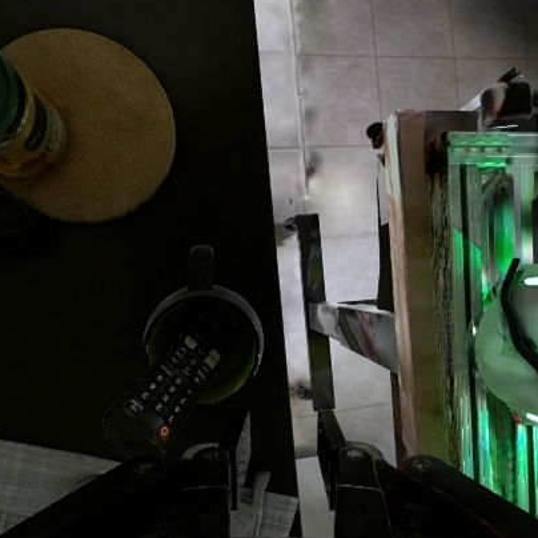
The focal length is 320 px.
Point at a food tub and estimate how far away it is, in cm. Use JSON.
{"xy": [32, 155], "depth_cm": 28.2}
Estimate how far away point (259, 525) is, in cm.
36.3
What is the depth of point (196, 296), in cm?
24.5
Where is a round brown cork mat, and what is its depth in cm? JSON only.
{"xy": [115, 131], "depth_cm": 32.2}
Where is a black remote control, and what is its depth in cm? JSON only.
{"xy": [165, 380], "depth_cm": 22.5}
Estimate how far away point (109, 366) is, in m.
0.340
